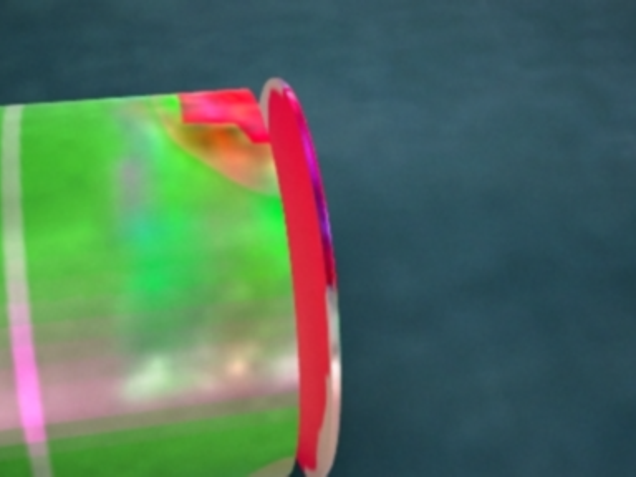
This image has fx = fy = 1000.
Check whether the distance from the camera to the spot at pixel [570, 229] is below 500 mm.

Yes.

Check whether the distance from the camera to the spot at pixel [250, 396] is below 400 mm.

Yes.

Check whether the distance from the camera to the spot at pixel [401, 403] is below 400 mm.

Yes.

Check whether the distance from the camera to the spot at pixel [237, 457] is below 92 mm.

No.

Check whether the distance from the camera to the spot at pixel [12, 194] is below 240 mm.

Yes.

